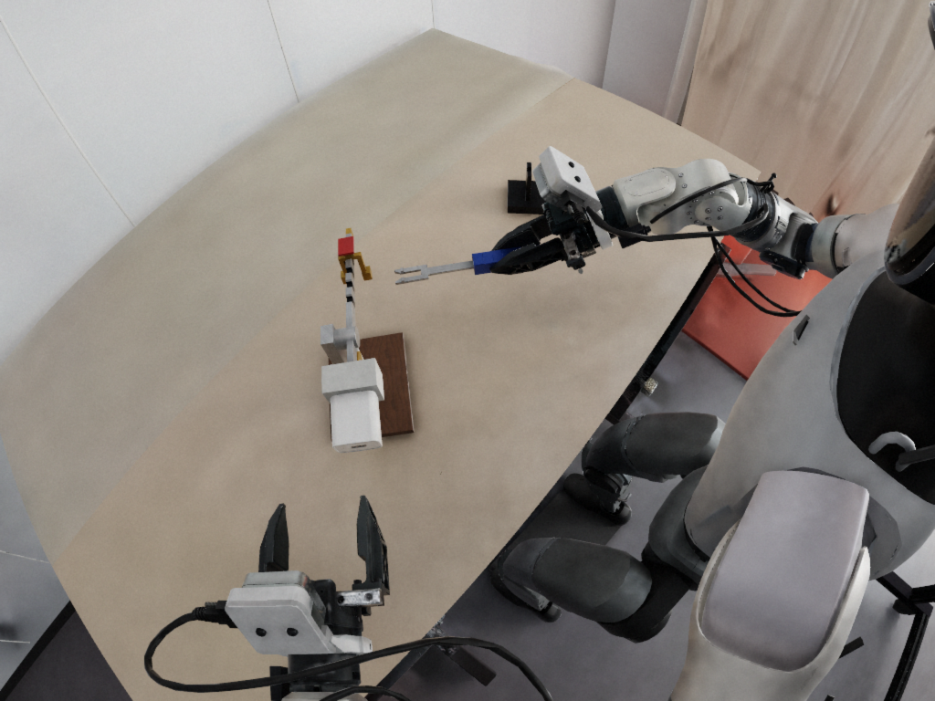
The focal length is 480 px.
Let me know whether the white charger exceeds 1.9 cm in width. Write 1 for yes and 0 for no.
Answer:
1
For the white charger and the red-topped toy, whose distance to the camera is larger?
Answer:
the red-topped toy
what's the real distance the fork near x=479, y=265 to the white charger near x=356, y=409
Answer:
18.9 cm
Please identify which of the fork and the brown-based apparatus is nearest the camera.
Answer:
the brown-based apparatus
